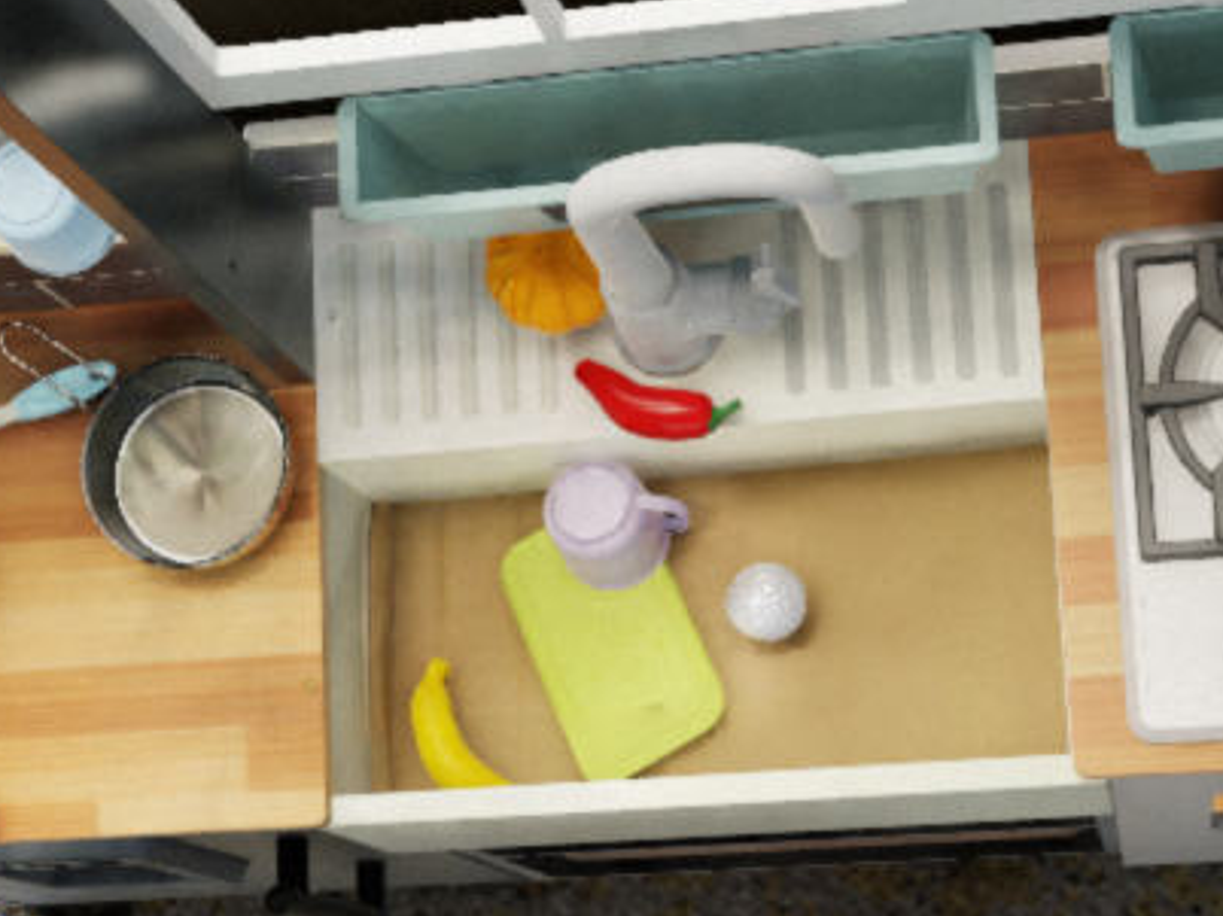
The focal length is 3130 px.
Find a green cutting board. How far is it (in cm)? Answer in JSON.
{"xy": [637, 695], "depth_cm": 142.2}
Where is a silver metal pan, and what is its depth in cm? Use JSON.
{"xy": [159, 488], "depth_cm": 140.8}
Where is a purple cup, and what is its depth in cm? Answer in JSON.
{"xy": [613, 531], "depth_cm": 139.6}
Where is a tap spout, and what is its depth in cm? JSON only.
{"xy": [613, 241], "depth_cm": 120.7}
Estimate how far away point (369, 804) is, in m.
1.37
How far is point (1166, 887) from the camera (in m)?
1.79
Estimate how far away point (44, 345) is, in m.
1.44
